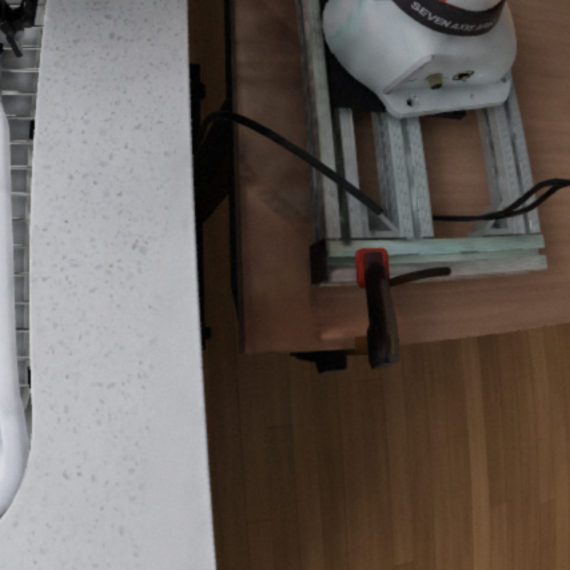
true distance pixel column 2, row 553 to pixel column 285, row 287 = 339 millimetres
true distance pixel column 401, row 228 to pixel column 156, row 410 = 307 millimetres
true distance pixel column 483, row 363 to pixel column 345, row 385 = 390 millimetres
